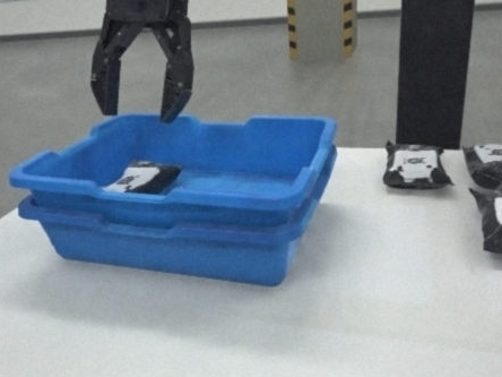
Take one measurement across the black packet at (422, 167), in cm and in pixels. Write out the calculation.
Actual span ≈ 7.7 cm
Endpoints: (386, 164), (445, 170)
Apparent span = √((445 - 386)² + (170 - 164)²) = 59 px
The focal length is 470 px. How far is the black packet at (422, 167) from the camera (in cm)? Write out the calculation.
Depth = focal length × actual span / apparent span = 470 × 7.7 / 59 = 61.3 cm
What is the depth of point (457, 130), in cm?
110.5
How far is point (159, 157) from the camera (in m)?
0.67
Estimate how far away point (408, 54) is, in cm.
106.7
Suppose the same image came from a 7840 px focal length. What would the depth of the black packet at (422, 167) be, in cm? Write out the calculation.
Depth = focal length × actual span / apparent span = 7840 × 7.7 / 59 = 1023.2 cm
